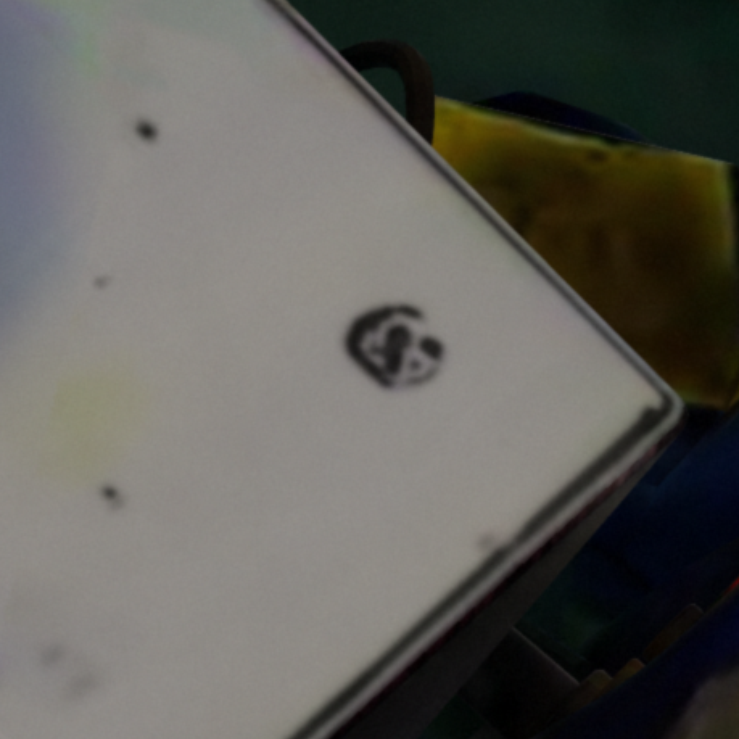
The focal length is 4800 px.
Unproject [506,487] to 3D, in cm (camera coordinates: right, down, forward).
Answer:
(1.4, 1.2, 49.1)

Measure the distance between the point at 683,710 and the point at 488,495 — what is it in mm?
201

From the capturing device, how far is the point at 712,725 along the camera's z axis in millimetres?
683

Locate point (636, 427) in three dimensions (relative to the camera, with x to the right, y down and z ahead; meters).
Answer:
(0.028, 0.006, 0.499)

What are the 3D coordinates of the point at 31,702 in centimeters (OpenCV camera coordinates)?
(-3.3, 3.2, 46.5)

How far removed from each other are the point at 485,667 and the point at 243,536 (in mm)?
279

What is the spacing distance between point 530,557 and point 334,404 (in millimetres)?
25

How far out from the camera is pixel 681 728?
688 millimetres

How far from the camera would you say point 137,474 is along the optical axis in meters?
0.479

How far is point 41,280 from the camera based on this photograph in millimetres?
485

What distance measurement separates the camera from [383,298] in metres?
0.496

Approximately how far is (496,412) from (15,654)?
60 millimetres

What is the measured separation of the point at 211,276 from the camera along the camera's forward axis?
0.491 m

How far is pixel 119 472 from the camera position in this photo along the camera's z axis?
1.570 feet

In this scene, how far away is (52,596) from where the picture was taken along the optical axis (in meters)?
0.470

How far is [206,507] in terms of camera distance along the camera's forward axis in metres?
0.480
